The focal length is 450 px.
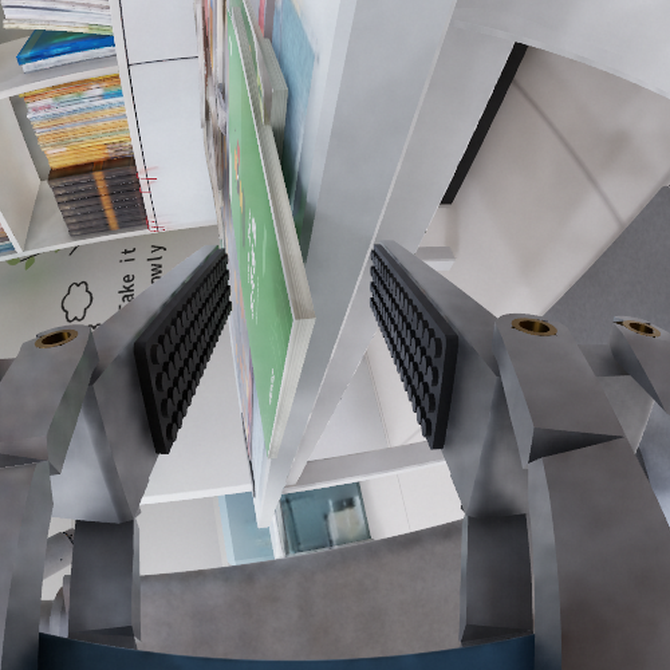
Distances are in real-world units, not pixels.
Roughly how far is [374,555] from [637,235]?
42.0 cm

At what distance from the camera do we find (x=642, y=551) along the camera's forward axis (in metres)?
0.020

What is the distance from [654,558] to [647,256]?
503mm

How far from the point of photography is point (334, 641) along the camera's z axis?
0.302m

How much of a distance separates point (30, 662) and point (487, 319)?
6.9 cm

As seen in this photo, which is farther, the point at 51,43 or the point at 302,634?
the point at 51,43

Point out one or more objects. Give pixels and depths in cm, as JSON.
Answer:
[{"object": "shelved book", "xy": [123, 162], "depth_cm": 94.3}, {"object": "green book", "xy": [275, 98], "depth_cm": 14.9}]

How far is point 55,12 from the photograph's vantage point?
0.584 meters

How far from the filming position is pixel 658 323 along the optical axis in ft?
1.293

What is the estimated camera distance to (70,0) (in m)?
0.576

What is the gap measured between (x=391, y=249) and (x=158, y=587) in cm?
32.5

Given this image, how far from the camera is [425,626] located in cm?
31.9

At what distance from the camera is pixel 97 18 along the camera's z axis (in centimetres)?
63.0

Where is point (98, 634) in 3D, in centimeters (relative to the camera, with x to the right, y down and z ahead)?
(-2.7, 3.4, 3.9)

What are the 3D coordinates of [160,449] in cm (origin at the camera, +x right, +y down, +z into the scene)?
(-2.8, 1.8, 6.8)

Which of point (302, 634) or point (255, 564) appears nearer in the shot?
point (302, 634)

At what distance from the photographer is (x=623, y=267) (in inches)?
17.13

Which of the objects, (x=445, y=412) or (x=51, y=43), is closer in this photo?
(x=445, y=412)
